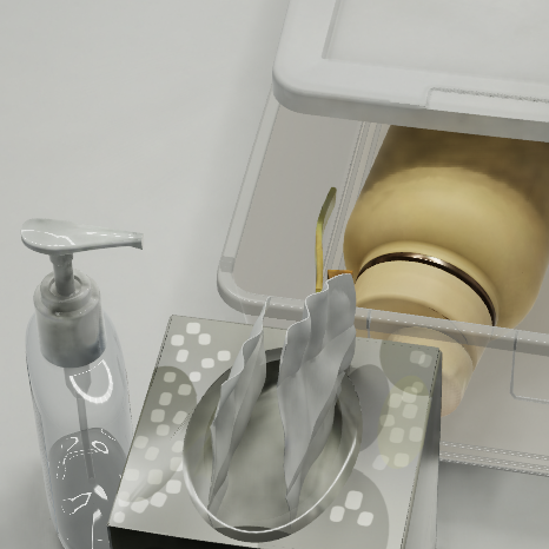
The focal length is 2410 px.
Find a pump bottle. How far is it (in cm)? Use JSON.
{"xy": [81, 345], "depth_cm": 98.3}
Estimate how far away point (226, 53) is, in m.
1.29
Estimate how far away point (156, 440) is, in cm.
93.9
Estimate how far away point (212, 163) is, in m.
1.23
